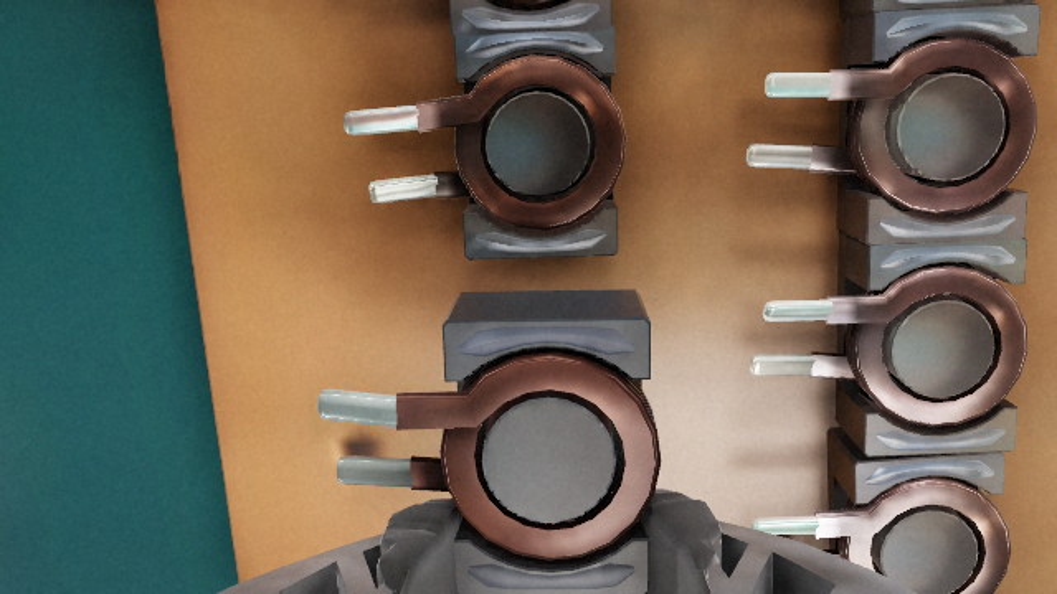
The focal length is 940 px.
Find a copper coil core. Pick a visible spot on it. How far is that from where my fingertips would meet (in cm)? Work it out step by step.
Where the fingertips would meet: at (552, 555), depth: about 11.8 cm
Copper coil core: at (915, 317), depth: about 13.8 cm
Ahead = object depth - fingertip depth = 13.8 - 11.8 = 2.0 cm
Right of the fingertips: about 5.4 cm
Down from the fingertips: about -2.9 cm
Total distance = sqrt(ahead^2 + right^2 + down^2) = sqrt(2.0^2 + 5.4^2 + (-2.9)^2) = 6.4 cm
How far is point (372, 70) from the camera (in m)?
0.148
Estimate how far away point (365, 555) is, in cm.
9.8
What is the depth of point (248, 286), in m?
0.156
